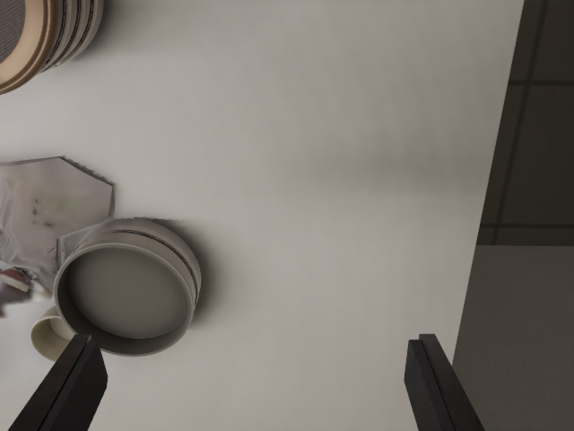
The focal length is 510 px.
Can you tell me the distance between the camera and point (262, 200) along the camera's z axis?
257 millimetres

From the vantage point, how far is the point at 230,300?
28.4cm

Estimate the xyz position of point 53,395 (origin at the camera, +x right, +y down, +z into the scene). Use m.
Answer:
(-0.052, 0.040, 0.114)

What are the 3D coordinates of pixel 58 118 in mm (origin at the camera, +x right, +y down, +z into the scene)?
(-107, -45, 239)

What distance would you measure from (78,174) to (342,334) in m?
0.165

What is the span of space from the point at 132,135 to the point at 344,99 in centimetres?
10.1

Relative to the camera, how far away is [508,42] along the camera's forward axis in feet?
0.729

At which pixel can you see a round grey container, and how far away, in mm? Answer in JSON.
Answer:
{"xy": [134, 277], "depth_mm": 260}

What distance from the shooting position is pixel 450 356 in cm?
30.0

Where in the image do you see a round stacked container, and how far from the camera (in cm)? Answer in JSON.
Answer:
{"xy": [79, 21], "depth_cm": 19.4}

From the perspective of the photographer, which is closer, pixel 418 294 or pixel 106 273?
pixel 106 273

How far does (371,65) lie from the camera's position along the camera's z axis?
227 mm

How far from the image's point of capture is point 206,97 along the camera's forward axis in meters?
0.234

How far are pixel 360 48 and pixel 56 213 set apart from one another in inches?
6.50

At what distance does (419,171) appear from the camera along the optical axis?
0.816 feet

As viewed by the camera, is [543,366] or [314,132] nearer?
[314,132]

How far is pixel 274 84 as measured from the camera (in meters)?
0.231

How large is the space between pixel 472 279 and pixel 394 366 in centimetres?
99.6

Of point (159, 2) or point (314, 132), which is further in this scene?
point (314, 132)
